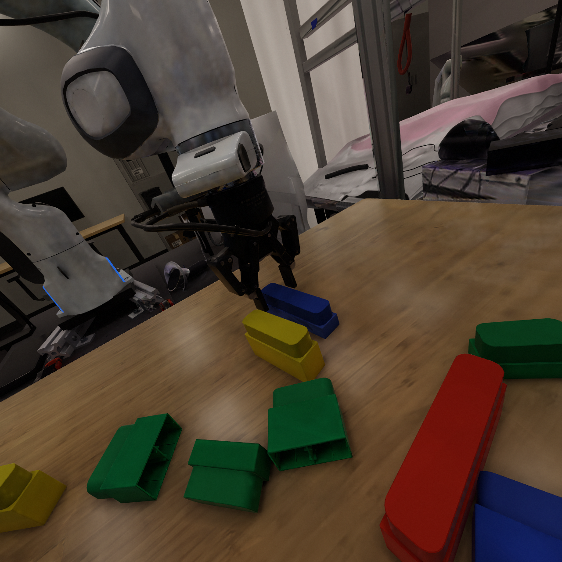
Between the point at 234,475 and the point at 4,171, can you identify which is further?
the point at 4,171

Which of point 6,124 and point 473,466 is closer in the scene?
point 473,466

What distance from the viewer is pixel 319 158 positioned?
132.2 cm

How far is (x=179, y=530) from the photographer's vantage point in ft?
0.667

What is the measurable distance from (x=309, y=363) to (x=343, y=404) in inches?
1.95

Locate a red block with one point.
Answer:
(472,382)

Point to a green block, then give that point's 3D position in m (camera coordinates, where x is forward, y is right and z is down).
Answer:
[116, 478], at (0.222, -0.143, 0.173)

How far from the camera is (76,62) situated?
0.748 feet

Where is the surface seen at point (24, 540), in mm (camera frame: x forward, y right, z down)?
(235, -236, 239)

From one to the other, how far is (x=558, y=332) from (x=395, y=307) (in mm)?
150

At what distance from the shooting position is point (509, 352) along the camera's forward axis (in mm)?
205

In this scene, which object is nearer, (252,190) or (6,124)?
(252,190)

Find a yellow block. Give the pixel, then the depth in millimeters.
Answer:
(282, 347), 269 millimeters

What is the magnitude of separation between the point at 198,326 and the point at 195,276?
1.196ft

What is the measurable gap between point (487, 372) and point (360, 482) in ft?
0.401

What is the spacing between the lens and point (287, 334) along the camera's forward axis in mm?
266

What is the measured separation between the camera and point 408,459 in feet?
0.481

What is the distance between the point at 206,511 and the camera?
0.208 meters

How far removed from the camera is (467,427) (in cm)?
15.0

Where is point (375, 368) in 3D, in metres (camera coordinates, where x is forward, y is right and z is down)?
(0.268, 0.099, 0.092)
